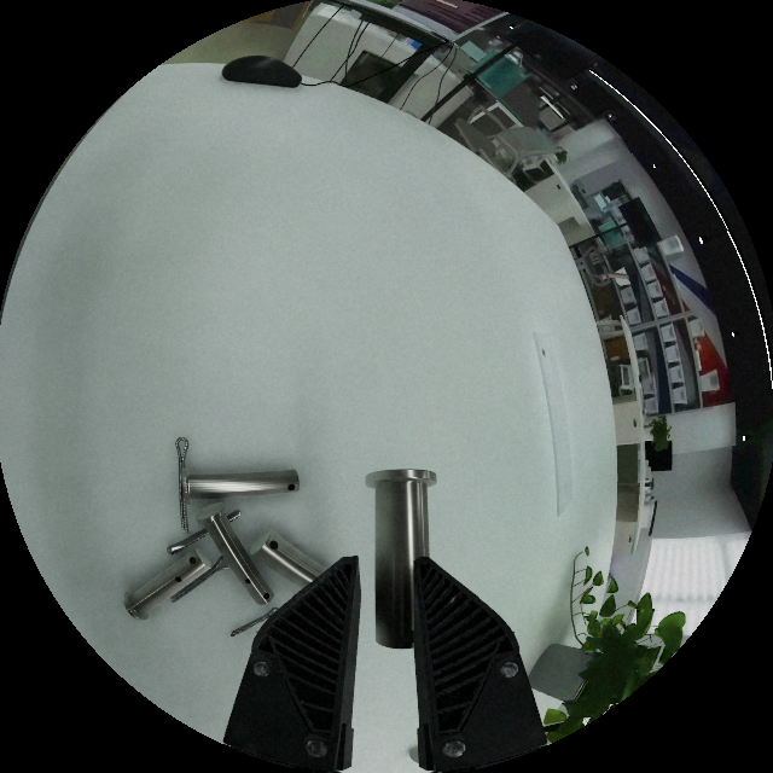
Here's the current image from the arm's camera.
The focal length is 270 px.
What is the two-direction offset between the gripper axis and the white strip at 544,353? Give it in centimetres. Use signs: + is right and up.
23.2, 4.9
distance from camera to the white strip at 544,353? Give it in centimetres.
35.9
